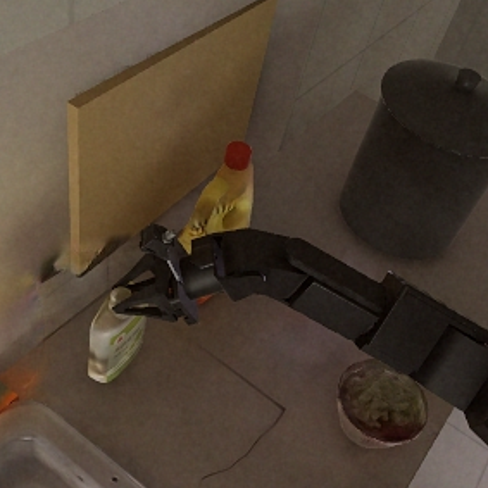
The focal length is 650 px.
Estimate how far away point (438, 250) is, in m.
1.255
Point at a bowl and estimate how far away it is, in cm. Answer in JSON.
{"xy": [364, 438], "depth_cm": 93.0}
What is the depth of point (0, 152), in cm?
67.4
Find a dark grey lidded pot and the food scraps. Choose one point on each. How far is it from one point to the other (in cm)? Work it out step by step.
Dark grey lidded pot: pixel (426, 107), depth: about 106.1 cm
Food scraps: pixel (388, 402), depth: about 95.7 cm
Offset in the image plane: about 47.3 cm
Depth offset = 106.1 - 95.7 = 10.4 cm
Distance = sqrt(offset in the image plane^2 + depth offset^2) = sqrt(47.3^2 + 10.4^2) = 48.4 cm
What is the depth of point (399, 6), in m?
1.496
